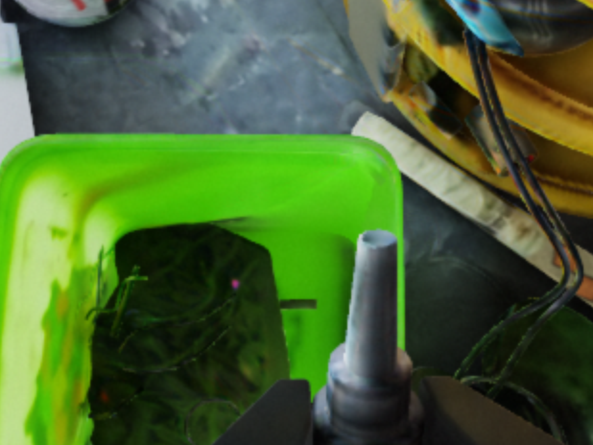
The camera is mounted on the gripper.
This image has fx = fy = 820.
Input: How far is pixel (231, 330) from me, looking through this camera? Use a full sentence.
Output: Pixel (231, 330) lies at roughly 299mm from the camera.
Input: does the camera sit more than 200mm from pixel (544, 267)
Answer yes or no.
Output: Yes.
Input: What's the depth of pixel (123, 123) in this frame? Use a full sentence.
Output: In camera coordinates, pixel (123, 123) has a depth of 356mm.
